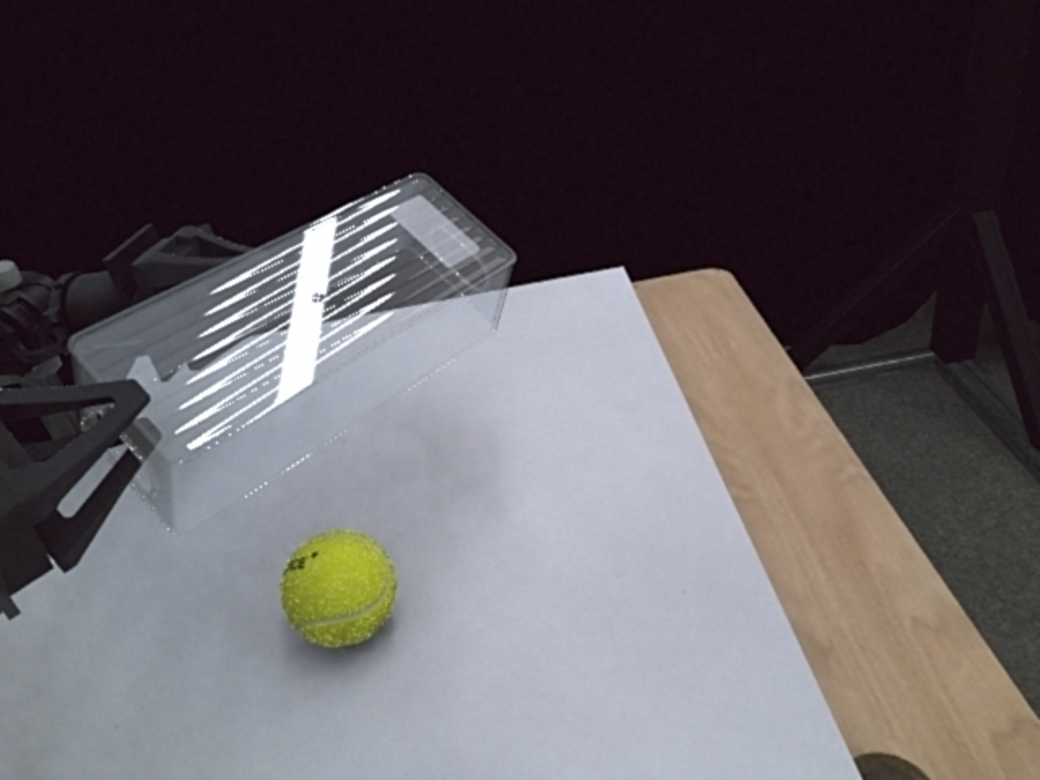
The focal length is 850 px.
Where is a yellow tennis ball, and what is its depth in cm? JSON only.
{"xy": [353, 584], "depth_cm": 46.9}
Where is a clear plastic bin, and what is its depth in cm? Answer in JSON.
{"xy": [257, 387], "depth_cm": 43.4}
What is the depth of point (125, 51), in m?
1.55
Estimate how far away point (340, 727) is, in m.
0.46
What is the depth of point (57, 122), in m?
1.61
